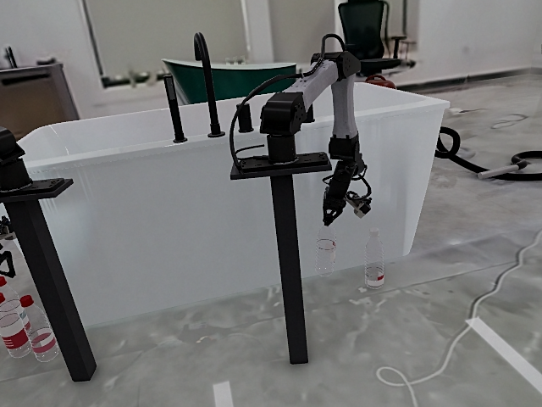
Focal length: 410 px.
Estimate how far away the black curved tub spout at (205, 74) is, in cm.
119.1
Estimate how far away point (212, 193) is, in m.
1.327
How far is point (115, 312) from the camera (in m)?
1.407
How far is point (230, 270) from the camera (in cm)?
144.9
